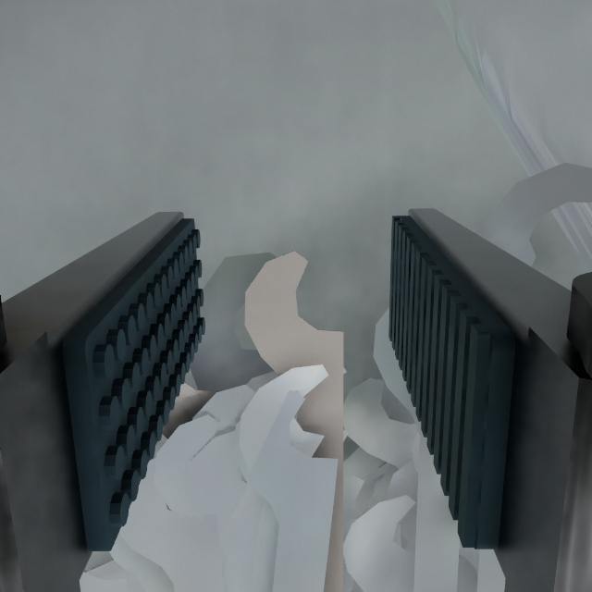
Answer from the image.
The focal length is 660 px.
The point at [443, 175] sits 23.2 cm from the camera.
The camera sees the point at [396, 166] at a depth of 23.2 cm.
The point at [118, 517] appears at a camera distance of 6.3 cm.
